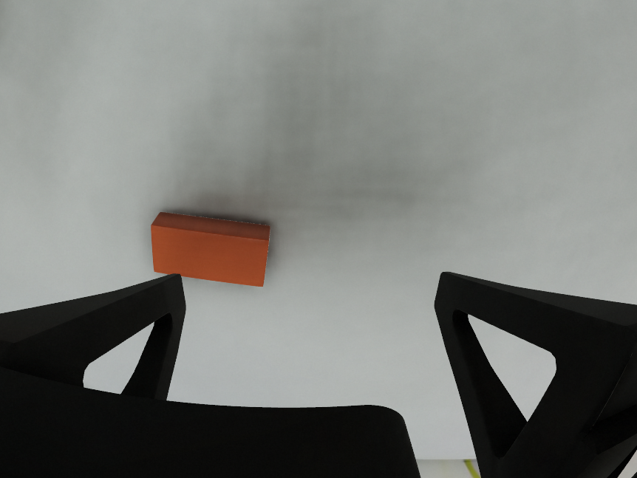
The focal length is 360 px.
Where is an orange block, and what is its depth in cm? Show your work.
Location: (198, 246)
Edges: (151, 241), (267, 256)
Size in the image = sqrt((267 - 151)^2 + (256 - 241)^2) = 117 px
Physical size ≈ 5.8 cm
Depth = focal length * physical size / size in the image = 360 * 5.8 / 117 = 17.8 cm
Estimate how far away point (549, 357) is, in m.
0.243
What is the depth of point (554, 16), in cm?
12.9
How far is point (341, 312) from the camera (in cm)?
20.9
